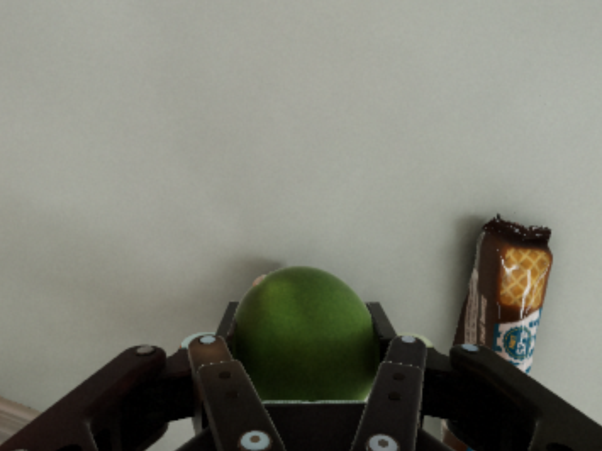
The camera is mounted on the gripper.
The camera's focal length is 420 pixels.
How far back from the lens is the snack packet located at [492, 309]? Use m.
0.187 meters
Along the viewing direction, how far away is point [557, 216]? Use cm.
20.3 centimeters
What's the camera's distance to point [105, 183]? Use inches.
7.5 inches
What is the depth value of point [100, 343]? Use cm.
20.6 centimeters
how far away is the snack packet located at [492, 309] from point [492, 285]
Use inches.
0.4 inches
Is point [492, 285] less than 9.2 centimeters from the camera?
nope
